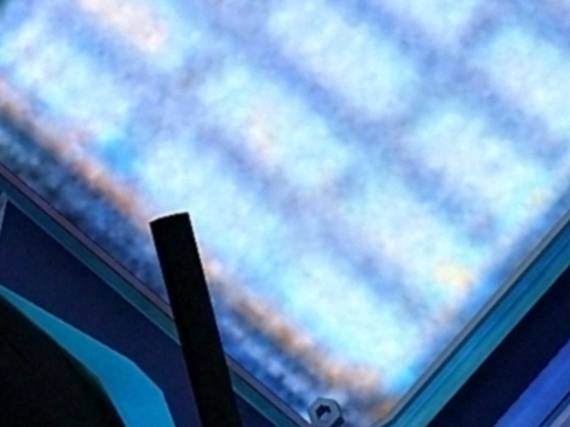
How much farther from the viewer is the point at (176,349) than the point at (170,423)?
5.6 in.
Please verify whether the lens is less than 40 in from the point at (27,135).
Yes.
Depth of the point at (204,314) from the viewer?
10.4 in.
